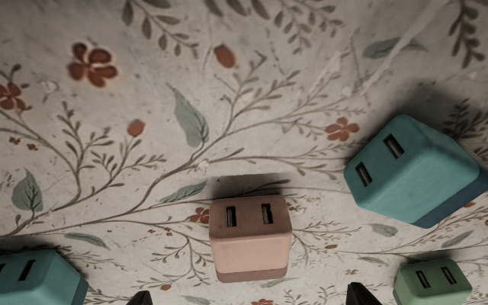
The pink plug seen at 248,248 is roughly 4 cm across.
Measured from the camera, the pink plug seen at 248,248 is 14 cm away.
